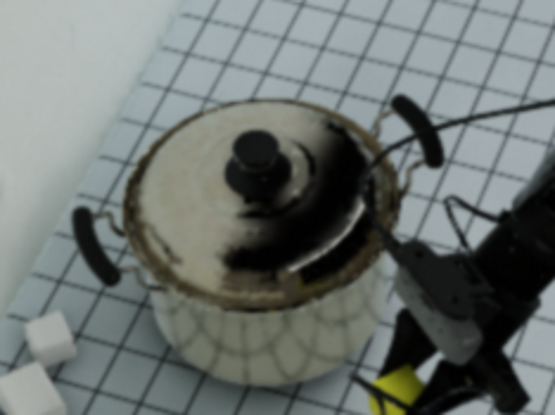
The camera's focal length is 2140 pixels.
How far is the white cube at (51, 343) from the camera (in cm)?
177.6
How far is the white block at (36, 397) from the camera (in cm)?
167.3
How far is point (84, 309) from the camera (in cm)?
178.3
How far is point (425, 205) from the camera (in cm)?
184.4
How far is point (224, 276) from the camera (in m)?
1.622
